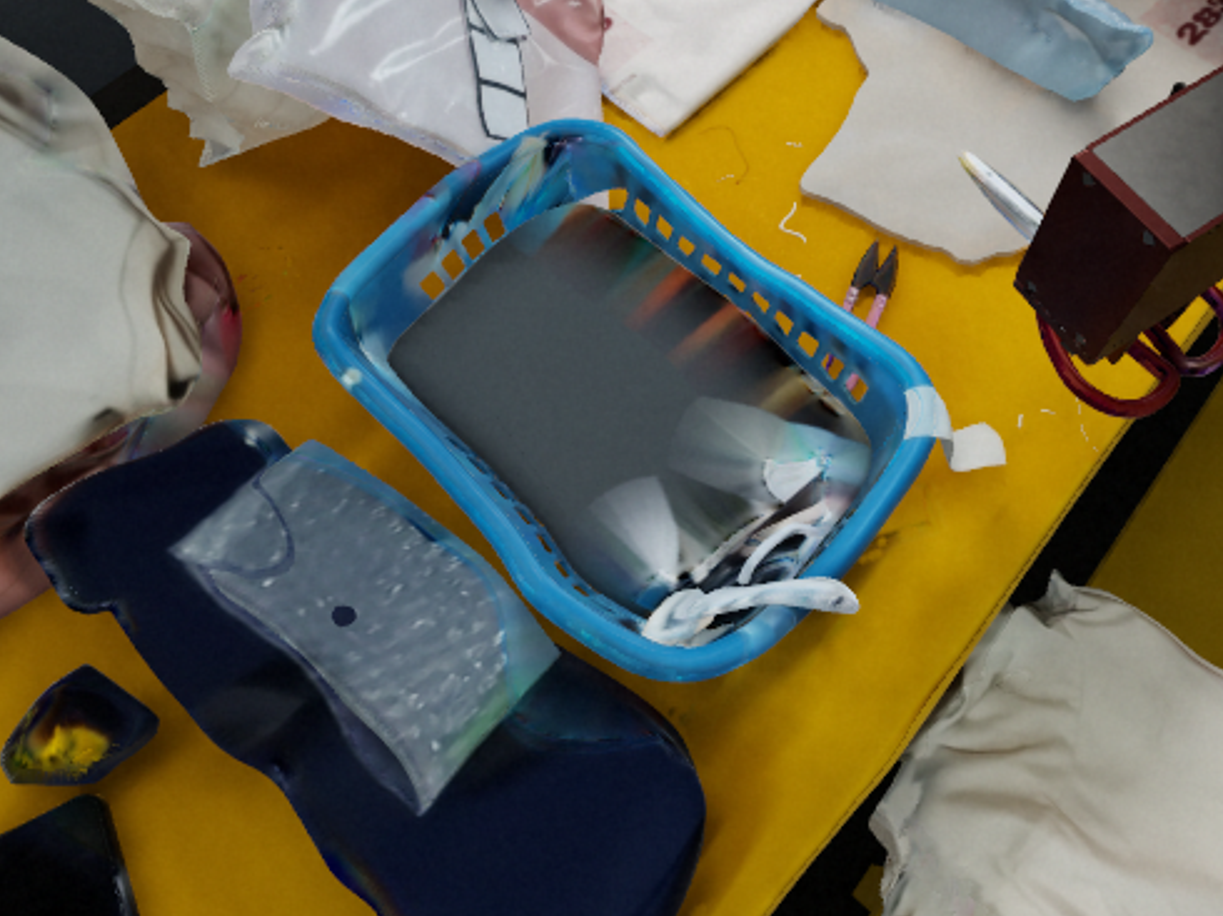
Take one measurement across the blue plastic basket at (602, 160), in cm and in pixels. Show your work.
Actual size ≈ 20.6 cm
Edge pixels: (494, 547), (777, 264)
Size in the image = √((777 - 494)² + (547 - 264)²) = 400 px
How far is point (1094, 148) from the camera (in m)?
0.31
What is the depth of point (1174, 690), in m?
0.69
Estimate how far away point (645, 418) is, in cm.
51.8
